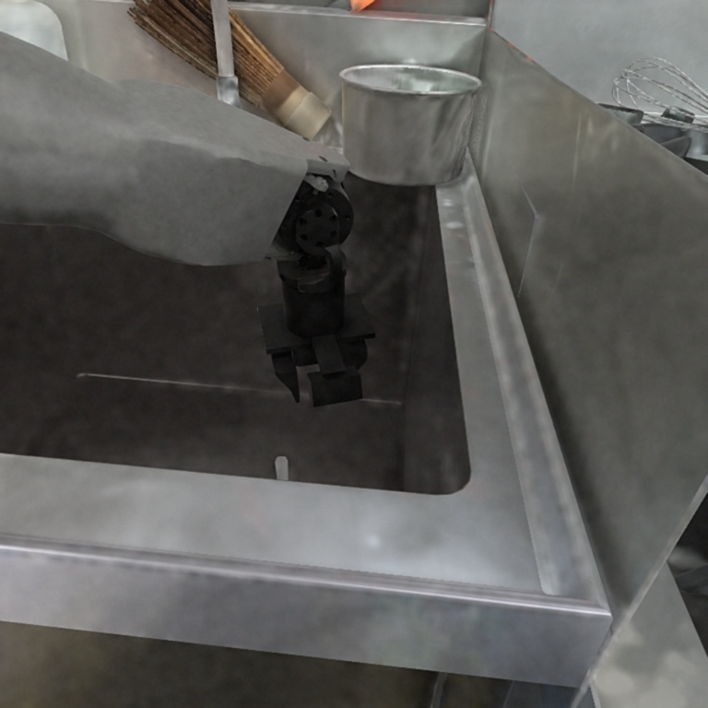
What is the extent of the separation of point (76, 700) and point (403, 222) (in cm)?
57.8

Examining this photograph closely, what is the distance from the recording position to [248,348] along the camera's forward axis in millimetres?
854

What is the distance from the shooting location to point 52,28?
0.678 m

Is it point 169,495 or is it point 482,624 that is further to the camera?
point 169,495

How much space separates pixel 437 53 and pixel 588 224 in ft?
1.679

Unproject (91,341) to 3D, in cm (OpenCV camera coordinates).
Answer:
(-38.9, -1.8, 87.1)

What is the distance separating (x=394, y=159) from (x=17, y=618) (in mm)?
544

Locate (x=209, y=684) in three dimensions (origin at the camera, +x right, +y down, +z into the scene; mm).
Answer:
(-92, 211, 375)

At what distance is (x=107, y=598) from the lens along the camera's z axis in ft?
0.762

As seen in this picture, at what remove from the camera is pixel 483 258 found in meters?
0.497

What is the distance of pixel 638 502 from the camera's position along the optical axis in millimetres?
214

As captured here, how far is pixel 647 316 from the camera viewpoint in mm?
225

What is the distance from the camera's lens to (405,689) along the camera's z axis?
0.359 metres

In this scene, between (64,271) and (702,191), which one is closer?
(702,191)

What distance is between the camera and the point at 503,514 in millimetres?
267

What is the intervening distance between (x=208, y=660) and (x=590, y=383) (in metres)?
0.278
